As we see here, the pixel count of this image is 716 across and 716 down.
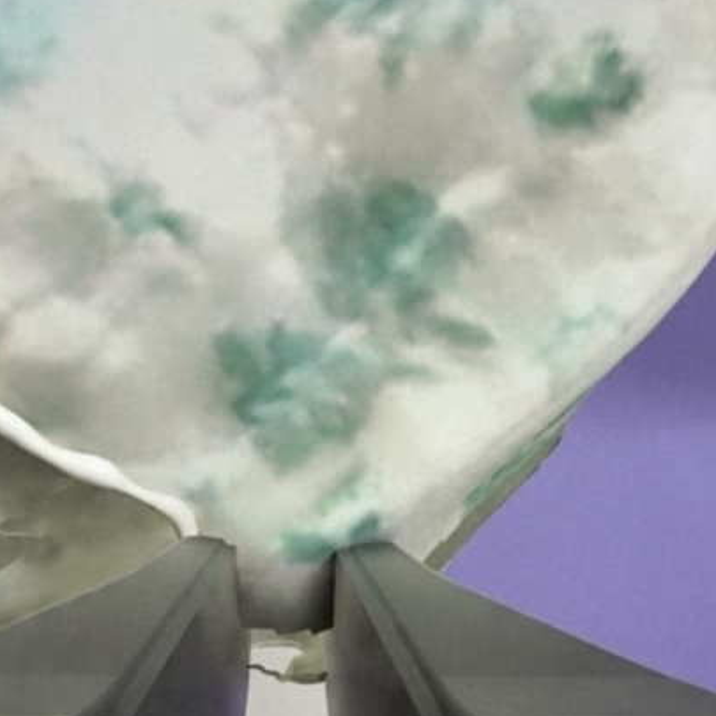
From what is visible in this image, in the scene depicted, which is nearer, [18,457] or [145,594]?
[145,594]

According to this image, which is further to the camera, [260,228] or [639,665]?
[260,228]

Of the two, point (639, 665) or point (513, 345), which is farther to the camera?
point (513, 345)

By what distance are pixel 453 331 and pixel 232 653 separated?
34mm

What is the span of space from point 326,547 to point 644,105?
4.6 centimetres

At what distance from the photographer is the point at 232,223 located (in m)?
0.077

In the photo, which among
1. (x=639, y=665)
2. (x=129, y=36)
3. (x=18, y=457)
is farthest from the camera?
(x=18, y=457)

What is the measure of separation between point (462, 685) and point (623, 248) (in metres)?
0.049

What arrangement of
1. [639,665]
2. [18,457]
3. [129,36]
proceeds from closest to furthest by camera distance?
1. [639,665]
2. [129,36]
3. [18,457]

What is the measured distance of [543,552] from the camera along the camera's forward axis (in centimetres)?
42.6

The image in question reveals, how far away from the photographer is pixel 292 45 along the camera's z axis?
0.237 feet

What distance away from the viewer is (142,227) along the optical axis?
0.074 meters

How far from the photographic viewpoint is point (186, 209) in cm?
7.5

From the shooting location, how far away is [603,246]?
80mm

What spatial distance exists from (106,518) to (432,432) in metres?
0.044

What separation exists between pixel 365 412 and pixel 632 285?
0.084 ft

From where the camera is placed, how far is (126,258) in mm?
74

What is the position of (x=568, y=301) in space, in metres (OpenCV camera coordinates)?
(0.018, -0.005, 0.080)

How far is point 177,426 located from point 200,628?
0.083ft

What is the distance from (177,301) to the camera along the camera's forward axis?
0.077m

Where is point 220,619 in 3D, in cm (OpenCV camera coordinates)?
(-1.0, 2.0, 6.9)

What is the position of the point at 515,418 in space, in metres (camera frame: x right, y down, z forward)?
(0.013, 0.005, 0.080)

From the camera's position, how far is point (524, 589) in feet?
1.383
